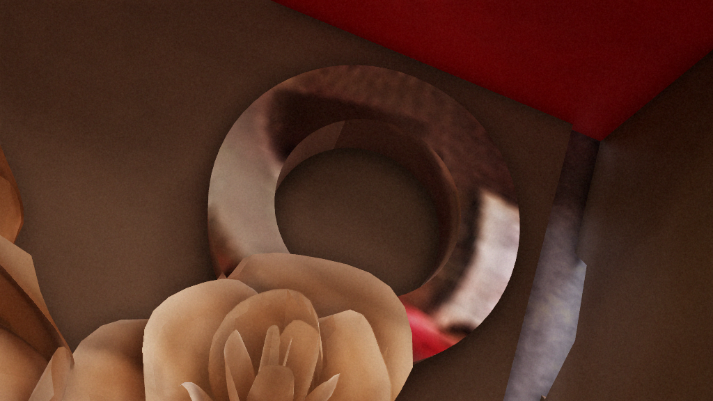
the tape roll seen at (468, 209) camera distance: 192 millimetres
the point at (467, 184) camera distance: 195 millimetres
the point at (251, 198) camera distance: 182 millimetres
